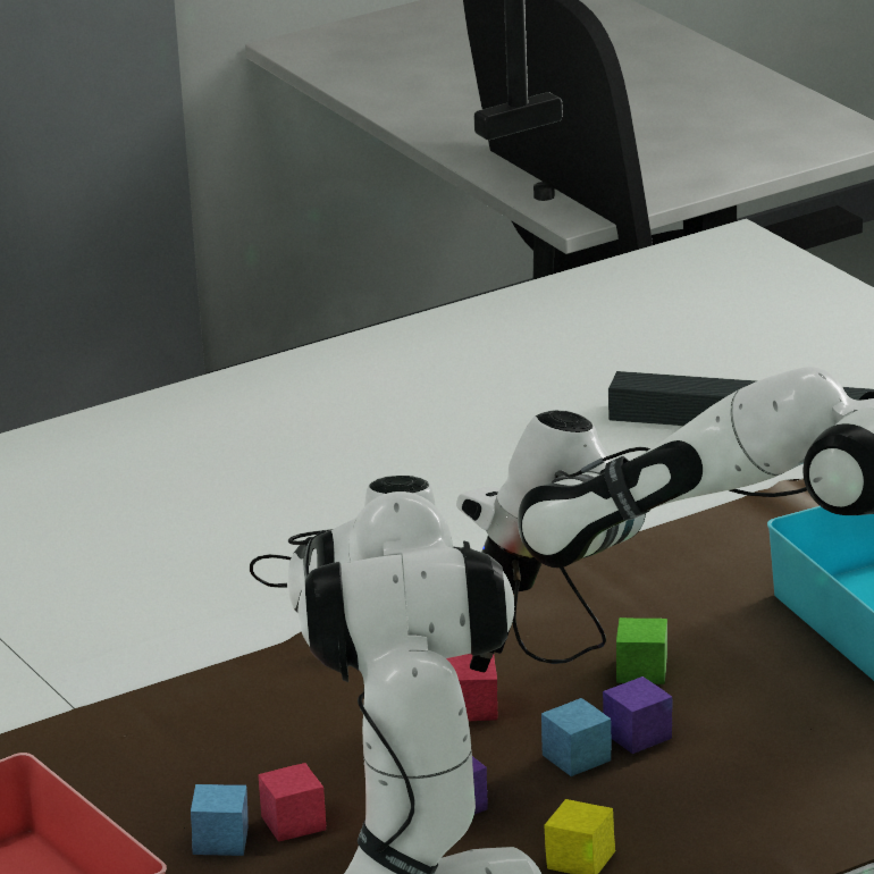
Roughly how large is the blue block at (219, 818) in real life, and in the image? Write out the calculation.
True span ≈ 8.4 cm
Edge pixels: (219, 785), (219, 854)
Span in pixels = 854 - 785 = 69 px
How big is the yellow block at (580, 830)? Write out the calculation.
True span ≈ 8.5 cm
Edge pixels: (573, 873), (586, 803)
Span in pixels = √((586 - 573)² + (873 - 803)²) = 71 px
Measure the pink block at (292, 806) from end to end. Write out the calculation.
True span ≈ 8.7 cm
Edge pixels: (283, 767), (300, 836)
Span in pixels = √((300 - 283)² + (836 - 767)²) = 71 px
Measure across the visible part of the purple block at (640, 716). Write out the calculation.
True span ≈ 8.6 cm
Edge pixels: (628, 682), (652, 746)
Span in pixels = √((652 - 628)² + (746 - 682)²) = 68 px
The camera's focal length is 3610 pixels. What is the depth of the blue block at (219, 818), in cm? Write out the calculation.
Depth = focal length × true span / span in pixels = 3610 × 8.4 / 69 = 439.5 cm
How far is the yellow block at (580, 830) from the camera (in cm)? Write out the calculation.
Depth = focal length × true span / span in pixels = 3610 × 8.5 / 71 = 432.2 cm
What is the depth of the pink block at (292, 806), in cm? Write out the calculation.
Depth = focal length × true span / span in pixels = 3610 × 8.7 / 71 = 442.4 cm
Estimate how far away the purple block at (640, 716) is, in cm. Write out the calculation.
Depth = focal length × true span / span in pixels = 3610 × 8.6 / 68 = 456.6 cm
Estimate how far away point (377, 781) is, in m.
3.662
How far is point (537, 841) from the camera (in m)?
4.324
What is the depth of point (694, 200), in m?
5.998
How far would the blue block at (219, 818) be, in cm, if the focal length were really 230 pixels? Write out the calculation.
Depth = focal length × true span / span in pixels = 230 × 8.4 / 69 = 28.0 cm
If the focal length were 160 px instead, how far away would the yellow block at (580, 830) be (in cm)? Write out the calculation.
Depth = focal length × true span / span in pixels = 160 × 8.5 / 71 = 19.2 cm
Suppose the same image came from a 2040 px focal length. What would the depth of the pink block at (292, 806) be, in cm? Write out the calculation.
Depth = focal length × true span / span in pixels = 2040 × 8.7 / 71 = 250.0 cm
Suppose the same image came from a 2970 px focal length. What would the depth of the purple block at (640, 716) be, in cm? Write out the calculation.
Depth = focal length × true span / span in pixels = 2970 × 8.6 / 68 = 375.6 cm
